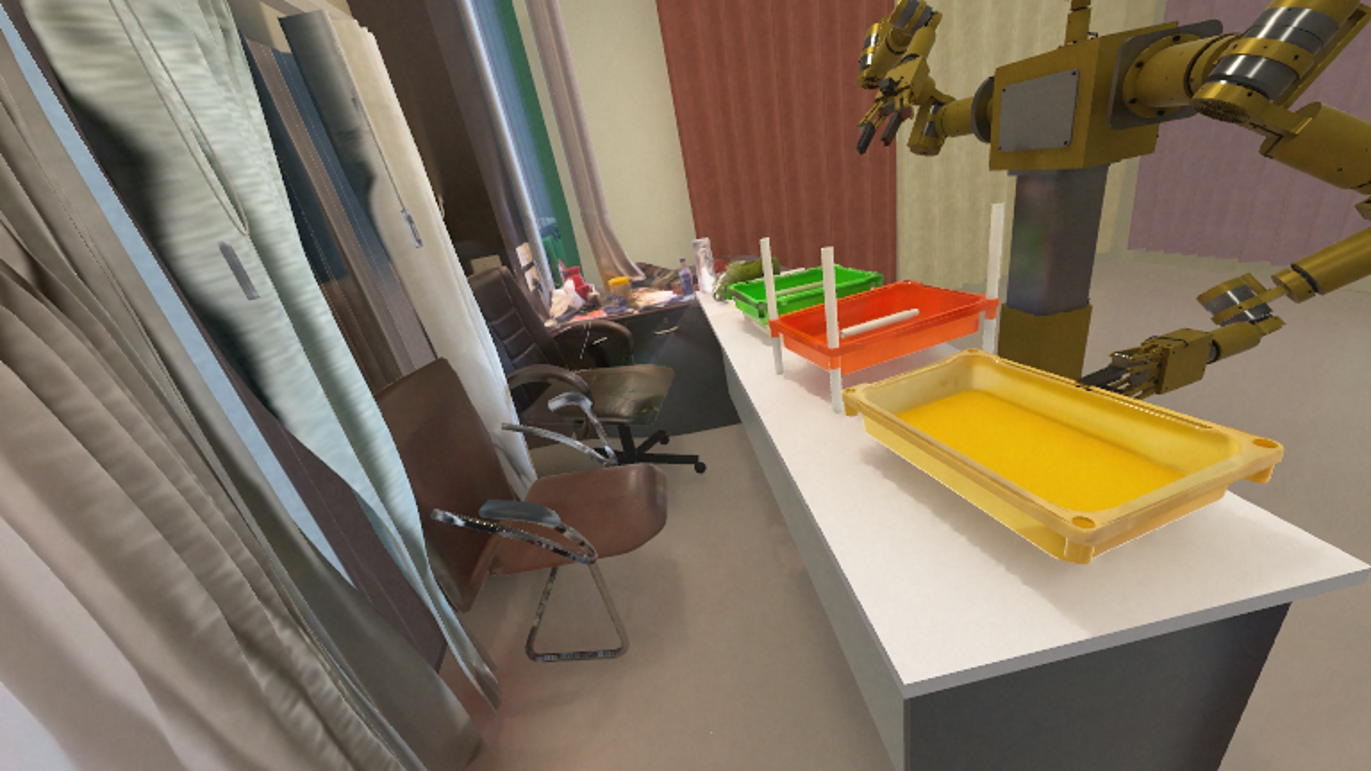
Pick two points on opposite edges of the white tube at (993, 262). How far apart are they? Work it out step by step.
True span ≈ 20.7 cm
Edge pixels: (991, 299), (998, 203)
Span in pixels = √((998 - 991)² + (299 - 203)²) = 96 px
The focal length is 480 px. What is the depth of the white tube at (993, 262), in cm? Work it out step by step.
Depth = focal length × true span / span in pixels = 480 × 20.7 / 96 = 103.5 cm
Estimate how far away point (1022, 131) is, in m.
1.219
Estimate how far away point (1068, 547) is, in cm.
52.6
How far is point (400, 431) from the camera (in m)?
1.211
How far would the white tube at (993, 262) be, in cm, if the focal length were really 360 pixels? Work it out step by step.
Depth = focal length × true span / span in pixels = 360 × 20.7 / 96 = 77.6 cm
